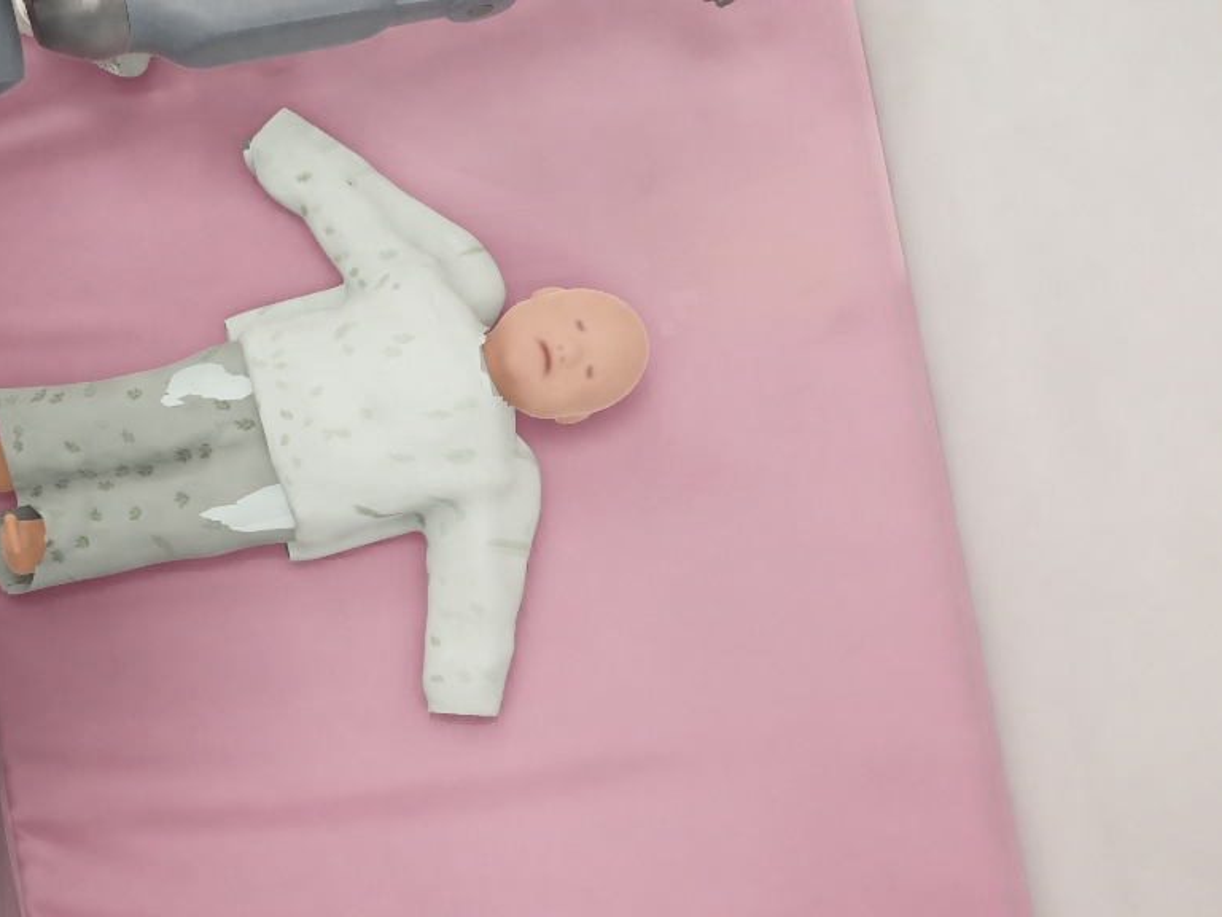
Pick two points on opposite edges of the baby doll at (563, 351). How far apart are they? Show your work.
Physical span ≈ 10.5 cm
Opposite edges: (534, 292), (594, 412)
Span in the image = √((594 − 534)² + (412 − 292)²) = 134 px
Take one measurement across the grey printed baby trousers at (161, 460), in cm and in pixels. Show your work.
Physical span ≈ 18.3 cm
Opposite edges: (14, 489), (267, 440)
Span in the image = √((267 − 14)² + (489 − 440)²) = 258 px
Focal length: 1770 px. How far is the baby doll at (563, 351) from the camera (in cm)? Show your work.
Distance from the camera = focal length × physical span / span in the image = 1770 × 10.5 / 134 = 138.7 cm
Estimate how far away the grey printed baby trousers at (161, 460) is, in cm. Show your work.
Distance from the camera = focal length × physical span / span in the image = 1770 × 18.3 / 258 = 125.5 cm
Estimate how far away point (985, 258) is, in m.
1.412
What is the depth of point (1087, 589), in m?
1.345
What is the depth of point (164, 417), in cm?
129.6
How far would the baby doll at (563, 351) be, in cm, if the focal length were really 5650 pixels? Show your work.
Distance from the camera = focal length × physical span / span in the image = 5650 × 10.5 / 134 = 442.7 cm
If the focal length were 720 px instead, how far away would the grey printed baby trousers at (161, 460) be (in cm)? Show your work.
Distance from the camera = focal length × physical span / span in the image = 720 × 18.3 / 258 = 51.1 cm
